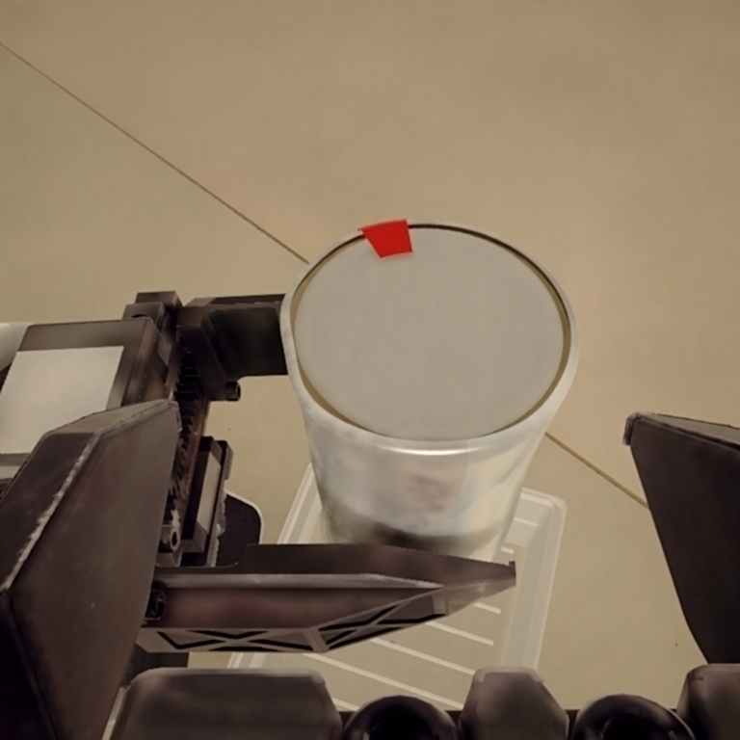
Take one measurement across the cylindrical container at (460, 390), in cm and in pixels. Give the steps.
Actual span ≈ 4.5 cm
Edge pixels: (288, 371), (561, 402)
Span in the image = sqrt((561 - 288)^2 + (402 - 371)^2) = 275 px
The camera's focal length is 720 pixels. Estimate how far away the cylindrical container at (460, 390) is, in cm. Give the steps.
Depth = focal length * actual span / span in the image = 720 * 4.5 / 275 = 11.8 cm
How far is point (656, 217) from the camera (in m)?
0.402
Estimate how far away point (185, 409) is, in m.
0.182
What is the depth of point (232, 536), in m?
0.224
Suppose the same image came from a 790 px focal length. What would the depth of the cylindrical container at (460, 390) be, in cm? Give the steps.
Depth = focal length * actual span / span in the image = 790 * 4.5 / 275 = 12.9 cm
